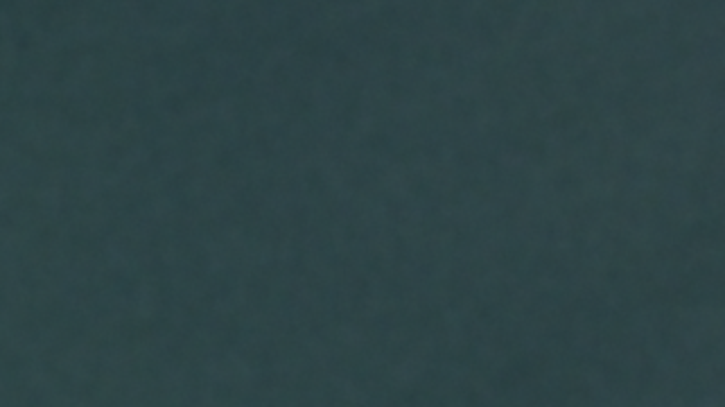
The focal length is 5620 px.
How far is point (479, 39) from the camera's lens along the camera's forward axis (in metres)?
1.719

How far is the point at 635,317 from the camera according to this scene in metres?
1.704

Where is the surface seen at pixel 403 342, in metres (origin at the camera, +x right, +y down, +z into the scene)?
(0.012, 0.042, 1.695)

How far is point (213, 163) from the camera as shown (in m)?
1.702

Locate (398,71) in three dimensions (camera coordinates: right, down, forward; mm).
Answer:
(11, -40, 1714)

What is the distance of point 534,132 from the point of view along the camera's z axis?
1.714 m

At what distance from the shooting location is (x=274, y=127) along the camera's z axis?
1706mm

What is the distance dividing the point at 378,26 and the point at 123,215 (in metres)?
0.099

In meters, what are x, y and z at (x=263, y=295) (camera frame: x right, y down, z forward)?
(-0.030, 0.028, 1.694)

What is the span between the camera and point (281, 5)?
1.715 meters

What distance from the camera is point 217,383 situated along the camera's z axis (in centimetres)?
168.7

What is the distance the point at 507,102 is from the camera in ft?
5.626

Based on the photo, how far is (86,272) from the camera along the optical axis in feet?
5.547
